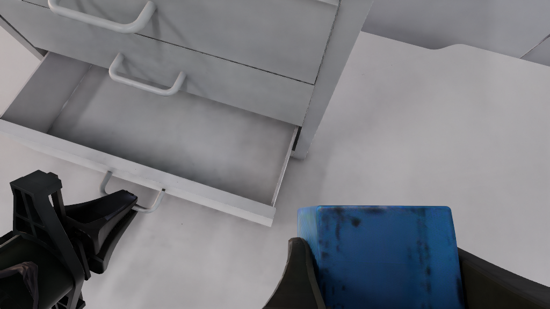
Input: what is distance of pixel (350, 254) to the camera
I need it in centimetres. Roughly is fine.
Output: roughly 9 cm
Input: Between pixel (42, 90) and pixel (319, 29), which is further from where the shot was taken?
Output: pixel (42, 90)
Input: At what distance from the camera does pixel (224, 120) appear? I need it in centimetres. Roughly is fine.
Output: roughly 37 cm
